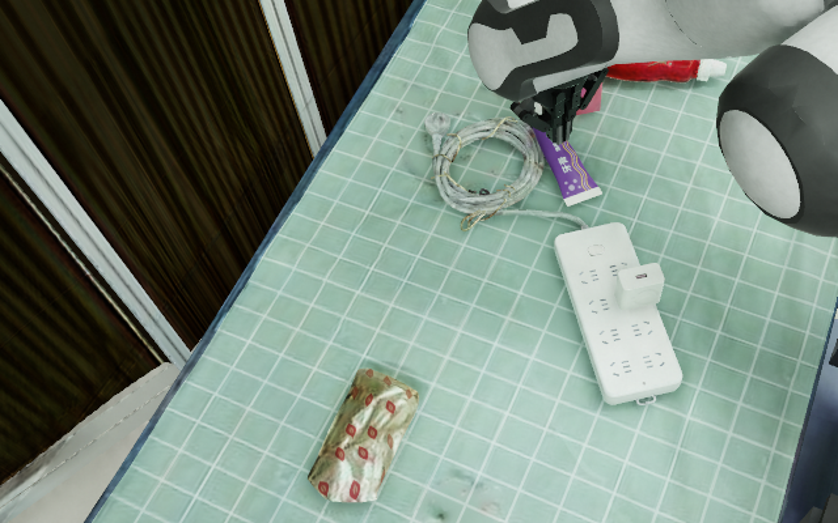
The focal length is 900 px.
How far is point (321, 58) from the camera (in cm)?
172.0
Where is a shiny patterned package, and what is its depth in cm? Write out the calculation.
Location: (362, 420)
Edges: (335, 502), (392, 377)
Size in the image = √((392 - 335)² + (502 - 377)²) = 137 px
True size ≈ 16.1 cm
Depth = focal length · true size / size in the image = 900 · 16.1 / 137 = 105.8 cm
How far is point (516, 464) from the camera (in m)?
1.026
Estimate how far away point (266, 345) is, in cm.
114.5
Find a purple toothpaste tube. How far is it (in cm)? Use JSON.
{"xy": [575, 178], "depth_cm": 120.9}
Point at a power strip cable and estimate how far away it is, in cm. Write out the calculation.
Location: (534, 213)
Edges: (500, 210), (582, 220)
Size in the image = √((582 - 500)² + (220 - 210)²) = 83 px
True size ≈ 11.0 cm
Depth = focal length · true size / size in the image = 900 · 11.0 / 83 = 119.3 cm
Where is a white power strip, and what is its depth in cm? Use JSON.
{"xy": [622, 373], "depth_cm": 103.8}
